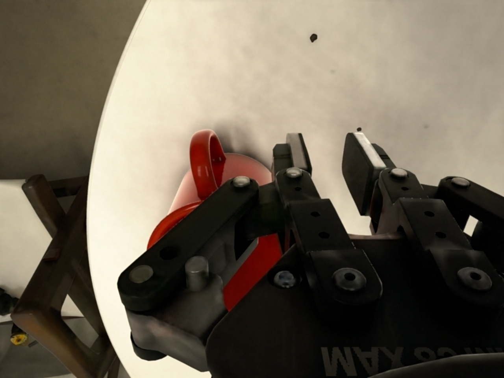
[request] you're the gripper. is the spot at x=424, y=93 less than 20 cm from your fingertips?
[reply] Yes.
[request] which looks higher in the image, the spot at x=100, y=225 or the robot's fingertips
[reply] The robot's fingertips.
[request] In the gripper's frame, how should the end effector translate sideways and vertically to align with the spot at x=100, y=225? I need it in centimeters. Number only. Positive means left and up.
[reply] (+15.8, -11.1)
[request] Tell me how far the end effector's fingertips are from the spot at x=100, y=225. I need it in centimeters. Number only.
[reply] 21.3
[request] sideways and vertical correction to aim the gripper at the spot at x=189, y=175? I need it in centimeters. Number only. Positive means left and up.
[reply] (+7.6, -5.2)
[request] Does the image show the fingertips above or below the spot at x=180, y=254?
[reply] Above.
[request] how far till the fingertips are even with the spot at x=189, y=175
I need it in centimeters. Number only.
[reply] 6.9
